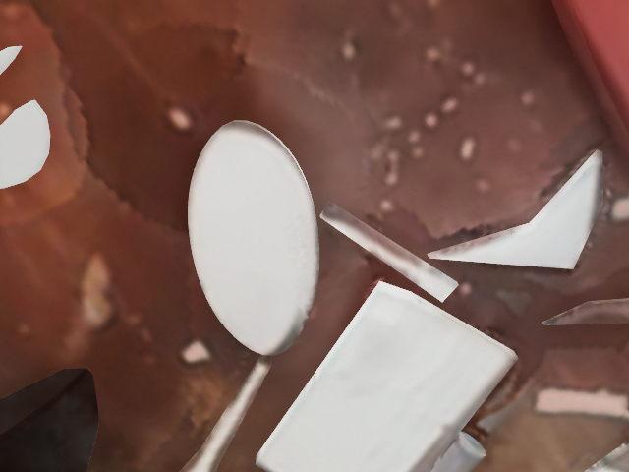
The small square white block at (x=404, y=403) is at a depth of 0.168m.
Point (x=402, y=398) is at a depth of 0.168m.
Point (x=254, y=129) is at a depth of 0.150m.
